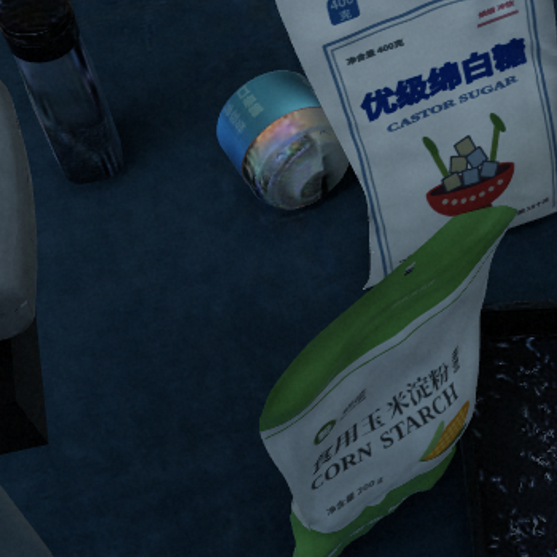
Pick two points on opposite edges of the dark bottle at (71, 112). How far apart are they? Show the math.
True span ≈ 4.1 cm
Opposite edges: (41, 124), (106, 99)
Apparent span = √((106 - 41)² + (124 - 99)²) = 70 px
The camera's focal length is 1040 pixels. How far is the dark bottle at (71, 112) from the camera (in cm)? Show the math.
Distance = focal length × true span / apparent span = 1040 × 4.1 / 70 = 60.9 cm
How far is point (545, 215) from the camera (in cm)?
61.8
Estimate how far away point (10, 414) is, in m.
0.23
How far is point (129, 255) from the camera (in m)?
0.62
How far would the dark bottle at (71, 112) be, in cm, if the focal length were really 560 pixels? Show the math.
Distance = focal length × true span / apparent span = 560 × 4.1 / 70 = 32.8 cm
